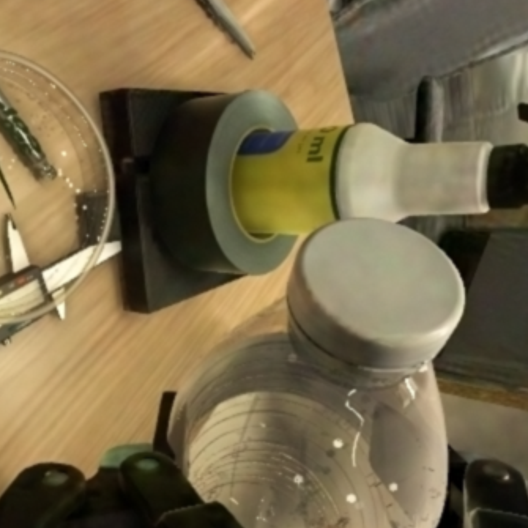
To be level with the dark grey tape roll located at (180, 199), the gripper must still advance 19.9cm.
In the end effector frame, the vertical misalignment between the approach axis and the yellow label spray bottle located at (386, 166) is 7.2cm up.
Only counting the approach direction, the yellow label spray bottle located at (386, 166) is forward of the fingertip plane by 15.8cm.
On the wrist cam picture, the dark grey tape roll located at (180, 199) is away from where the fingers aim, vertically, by 5.1cm up.
